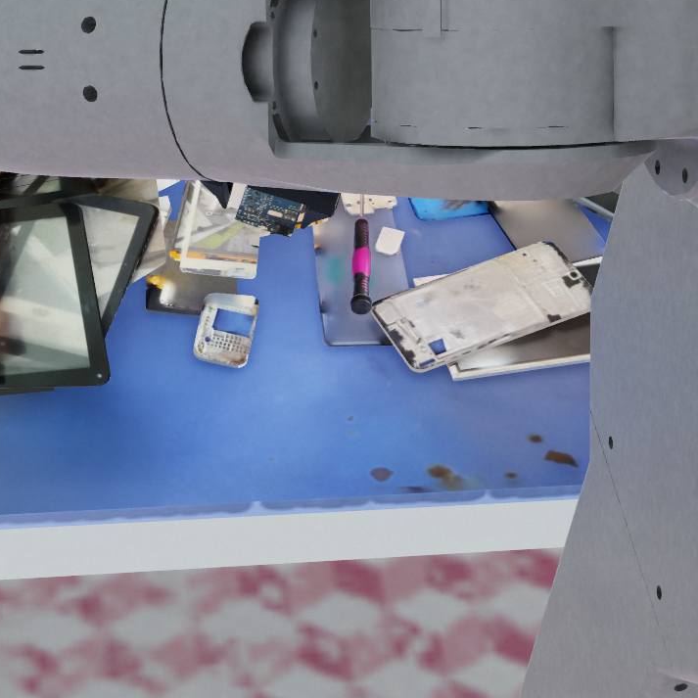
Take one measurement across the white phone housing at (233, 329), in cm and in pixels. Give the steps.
Physical size ≈ 4.4 cm
Edges: (198, 322), (253, 334)
Size in pixels = √((253 - 198)² + (334 - 322)²) = 56 px
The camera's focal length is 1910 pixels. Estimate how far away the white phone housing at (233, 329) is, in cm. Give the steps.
Distance = focal length × physical size / size in pixels = 1910 × 4.4 / 56 = 150.1 cm
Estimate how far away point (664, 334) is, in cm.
99.8
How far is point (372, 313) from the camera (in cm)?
151.7
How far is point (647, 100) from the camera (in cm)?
75.7
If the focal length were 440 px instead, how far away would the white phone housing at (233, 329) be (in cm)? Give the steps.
Distance = focal length × physical size / size in pixels = 440 × 4.4 / 56 = 34.6 cm
